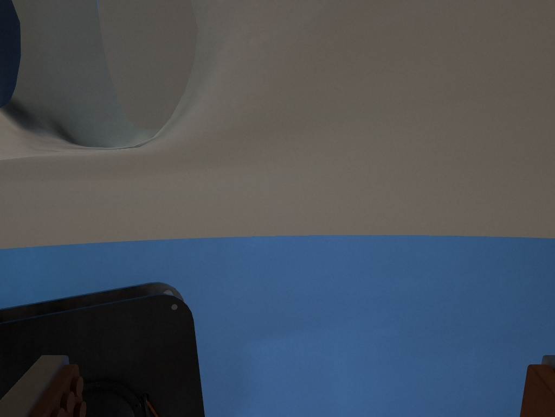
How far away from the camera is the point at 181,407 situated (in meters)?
1.106

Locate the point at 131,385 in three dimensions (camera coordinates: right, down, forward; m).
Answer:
(-0.297, 0.358, 1.064)

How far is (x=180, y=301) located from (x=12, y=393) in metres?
1.026

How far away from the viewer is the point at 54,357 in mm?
88

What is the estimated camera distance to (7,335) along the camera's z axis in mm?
974

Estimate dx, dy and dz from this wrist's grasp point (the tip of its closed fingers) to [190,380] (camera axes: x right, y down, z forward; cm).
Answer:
(-18.8, 33.0, 100.3)

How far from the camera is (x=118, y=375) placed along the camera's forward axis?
1.053m

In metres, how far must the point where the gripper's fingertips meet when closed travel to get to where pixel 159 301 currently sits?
1.004

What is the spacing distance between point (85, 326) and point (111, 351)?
0.074 meters

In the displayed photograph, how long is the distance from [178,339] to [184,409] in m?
0.155

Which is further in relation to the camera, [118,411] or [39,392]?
[118,411]

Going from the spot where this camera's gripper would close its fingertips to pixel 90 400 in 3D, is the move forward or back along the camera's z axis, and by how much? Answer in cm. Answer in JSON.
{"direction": "forward", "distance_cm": 88.5}

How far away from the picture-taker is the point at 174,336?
1083 millimetres

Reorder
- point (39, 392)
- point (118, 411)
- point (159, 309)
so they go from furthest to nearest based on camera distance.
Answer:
point (159, 309) > point (118, 411) > point (39, 392)

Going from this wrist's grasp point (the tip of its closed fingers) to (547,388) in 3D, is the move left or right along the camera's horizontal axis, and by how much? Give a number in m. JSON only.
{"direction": "right", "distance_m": 0.037}

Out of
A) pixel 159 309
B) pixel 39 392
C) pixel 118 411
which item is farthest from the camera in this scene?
pixel 159 309

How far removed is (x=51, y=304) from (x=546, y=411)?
1138 millimetres

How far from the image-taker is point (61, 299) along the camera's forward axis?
1091 millimetres

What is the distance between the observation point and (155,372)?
1.078 m

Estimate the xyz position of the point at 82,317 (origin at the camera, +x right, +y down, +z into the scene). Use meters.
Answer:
(-0.379, 0.212, 1.016)

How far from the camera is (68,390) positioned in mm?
84

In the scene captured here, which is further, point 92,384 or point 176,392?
point 176,392

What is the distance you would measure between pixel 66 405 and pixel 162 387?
1082 millimetres

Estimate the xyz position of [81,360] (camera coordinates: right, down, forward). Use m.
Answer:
(-0.383, 0.297, 1.025)

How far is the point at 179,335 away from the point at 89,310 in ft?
0.615

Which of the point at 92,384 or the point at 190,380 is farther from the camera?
the point at 190,380

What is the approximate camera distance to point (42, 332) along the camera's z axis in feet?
3.262
